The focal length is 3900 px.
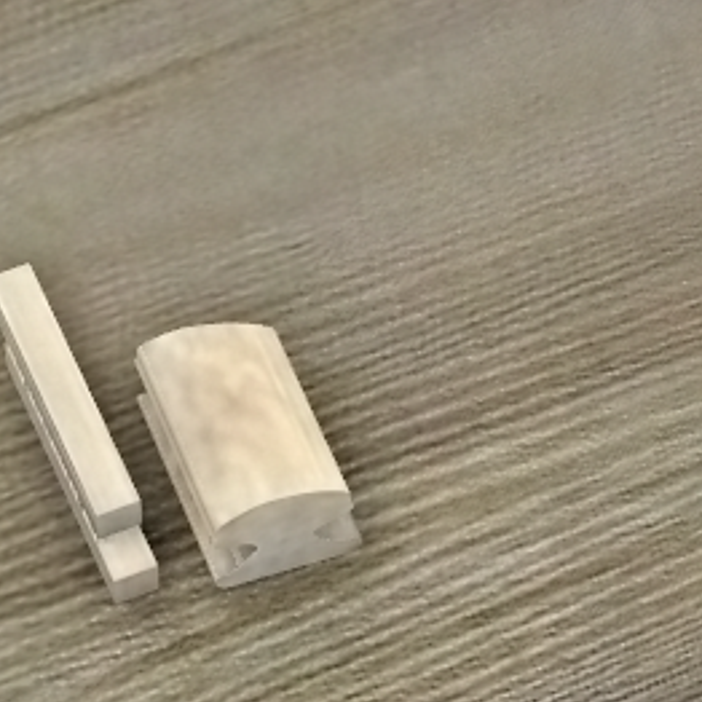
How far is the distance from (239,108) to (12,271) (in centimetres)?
8.3

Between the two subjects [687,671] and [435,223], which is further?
[435,223]

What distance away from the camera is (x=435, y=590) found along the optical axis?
2.819 feet

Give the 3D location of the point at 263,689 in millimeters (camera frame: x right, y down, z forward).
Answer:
(-19, 73, 845)

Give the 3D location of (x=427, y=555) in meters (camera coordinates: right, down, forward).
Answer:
(0.017, 0.045, 0.864)

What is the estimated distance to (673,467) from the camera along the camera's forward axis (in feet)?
2.879

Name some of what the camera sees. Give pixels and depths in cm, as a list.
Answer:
- wooden block (250, 526): 84.4 cm
- square wooden stick (103, 478): 85.2 cm

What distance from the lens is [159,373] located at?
2.829 feet

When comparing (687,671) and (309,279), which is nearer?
(687,671)

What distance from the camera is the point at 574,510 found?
0.871 meters

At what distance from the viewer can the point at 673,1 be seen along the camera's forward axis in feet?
3.134

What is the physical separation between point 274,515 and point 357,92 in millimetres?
138

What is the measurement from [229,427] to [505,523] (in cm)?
6.7

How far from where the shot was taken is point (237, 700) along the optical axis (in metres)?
0.844

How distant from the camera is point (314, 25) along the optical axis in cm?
95.1

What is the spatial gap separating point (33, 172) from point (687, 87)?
0.520ft

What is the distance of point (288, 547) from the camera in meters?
0.855
